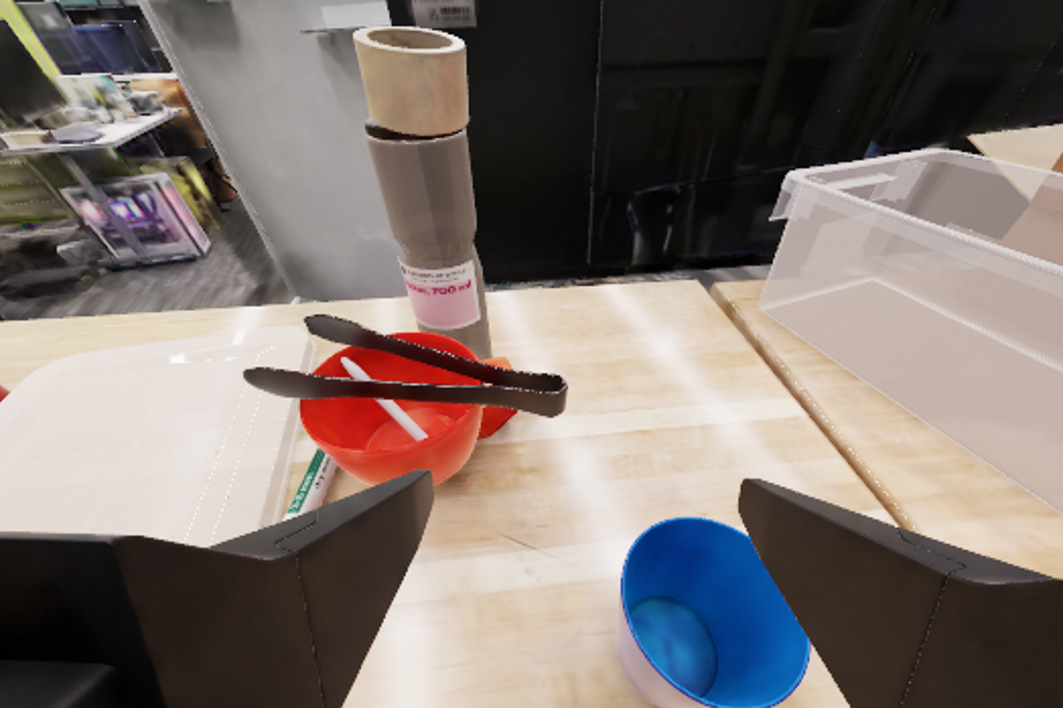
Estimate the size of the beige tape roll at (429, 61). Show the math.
Physical size ≈ 6.1 cm
Edge pixels: (363, 81), (466, 81)
Size in pixels = 466 − 363 = 103 px
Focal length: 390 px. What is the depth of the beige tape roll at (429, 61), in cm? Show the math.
Depth = focal length × physical size / size in pixels = 390 × 6.1 / 103 = 23.1 cm
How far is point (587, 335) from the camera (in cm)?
48.0
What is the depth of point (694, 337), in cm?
47.7
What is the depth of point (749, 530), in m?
0.10
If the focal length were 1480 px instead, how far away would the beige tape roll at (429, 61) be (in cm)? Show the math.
Depth = focal length × physical size / size in pixels = 1480 × 6.1 / 103 = 87.7 cm
